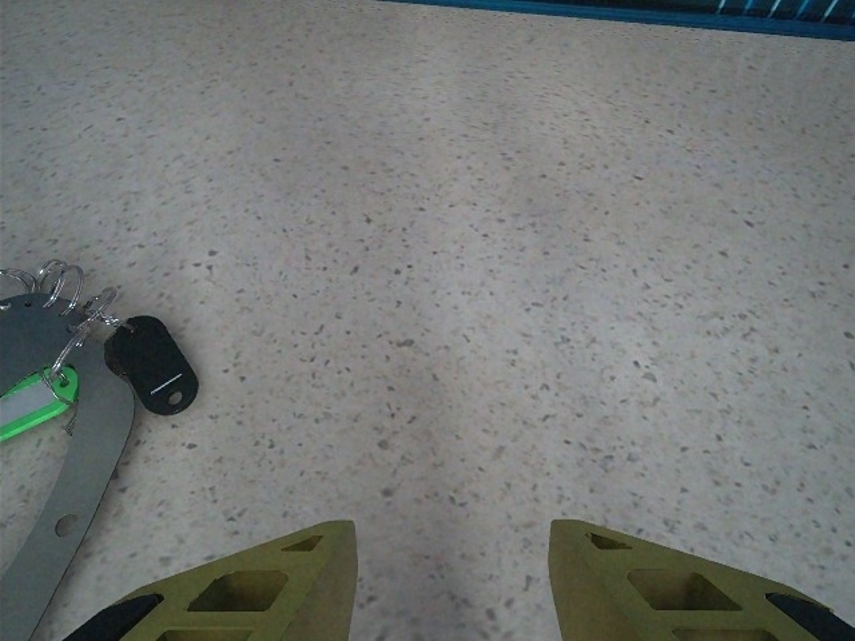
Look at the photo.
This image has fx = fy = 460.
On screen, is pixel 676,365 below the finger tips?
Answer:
No.
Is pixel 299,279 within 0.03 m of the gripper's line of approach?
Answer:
No.
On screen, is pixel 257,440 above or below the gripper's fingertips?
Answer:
Above.
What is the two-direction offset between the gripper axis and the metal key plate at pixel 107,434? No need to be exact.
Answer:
0.13 m to the left; 0.03 m down.
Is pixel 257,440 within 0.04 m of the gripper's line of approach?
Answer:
No.
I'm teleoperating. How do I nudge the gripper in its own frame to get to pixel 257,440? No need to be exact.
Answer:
0.07 m to the left; 0.03 m down; 0.08 m forward.
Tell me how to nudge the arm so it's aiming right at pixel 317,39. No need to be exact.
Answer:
0.09 m to the left; 0.15 m up.
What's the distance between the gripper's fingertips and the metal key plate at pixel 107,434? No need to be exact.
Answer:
0.15 m.
